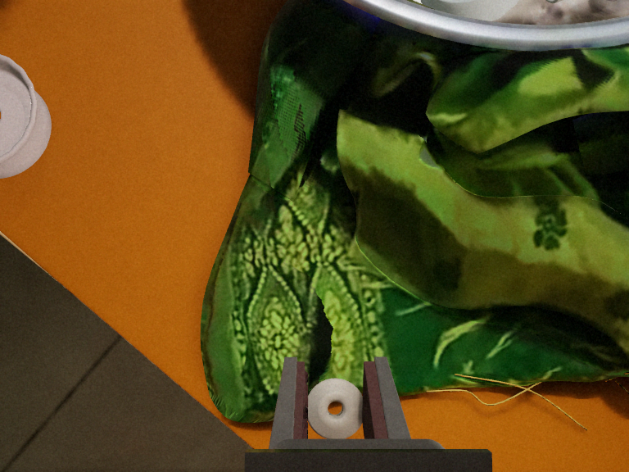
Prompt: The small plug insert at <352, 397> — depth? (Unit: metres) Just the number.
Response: 0.197

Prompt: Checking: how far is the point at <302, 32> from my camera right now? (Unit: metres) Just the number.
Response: 0.250

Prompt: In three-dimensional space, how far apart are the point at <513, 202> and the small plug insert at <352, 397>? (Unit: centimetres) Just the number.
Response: 8.8

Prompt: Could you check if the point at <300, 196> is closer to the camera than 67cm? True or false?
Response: True.

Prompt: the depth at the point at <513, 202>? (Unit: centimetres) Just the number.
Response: 23.3

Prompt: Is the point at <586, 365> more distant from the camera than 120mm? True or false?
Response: True.

